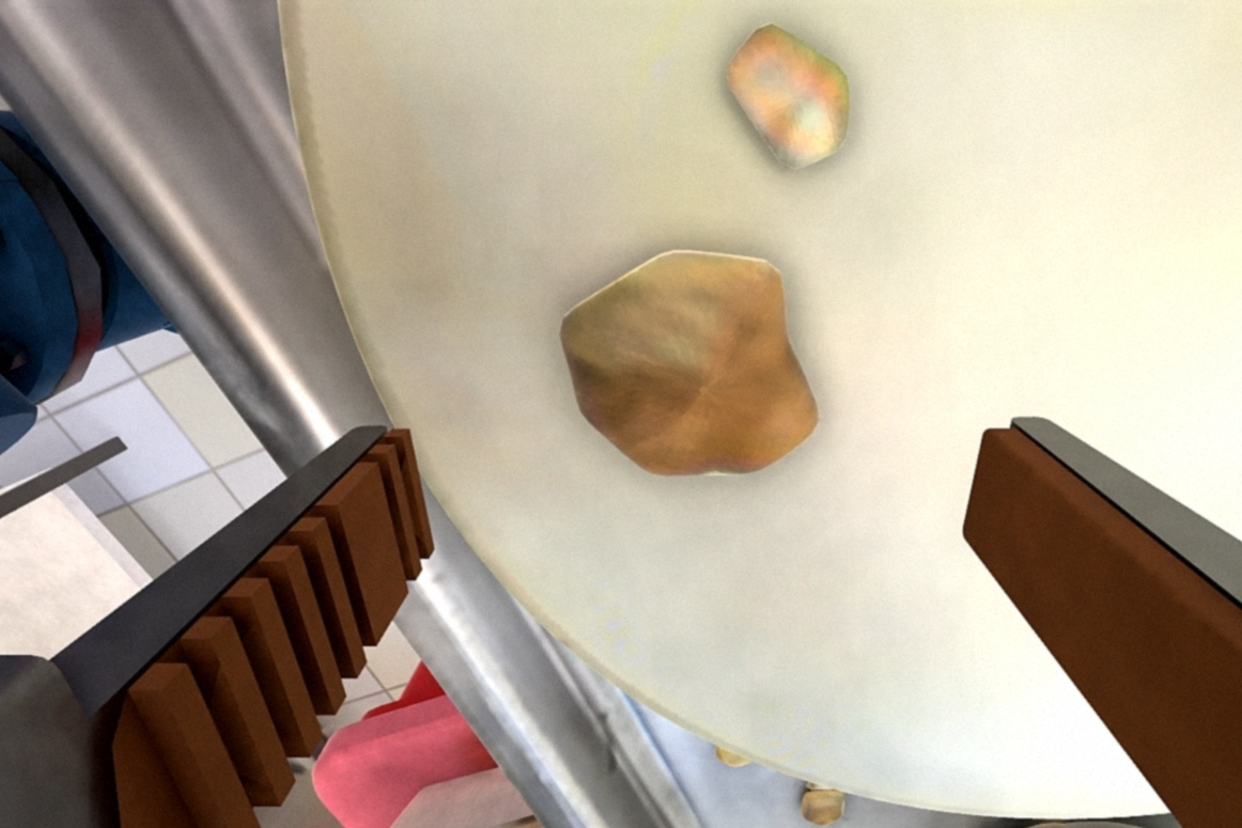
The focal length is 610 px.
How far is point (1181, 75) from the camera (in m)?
0.108
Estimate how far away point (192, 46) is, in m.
0.171
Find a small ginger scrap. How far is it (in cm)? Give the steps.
Pixel: (804, 113)
Opposite edges: (752, 32), (836, 151)
Size in the image = √((836 - 752)² + (151 - 32)²) = 146 px
Actual size ≈ 2.4 cm
Depth = focal length · actual size / size in the image = 610 · 2.4 / 146 = 10.0 cm
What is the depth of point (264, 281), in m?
0.184
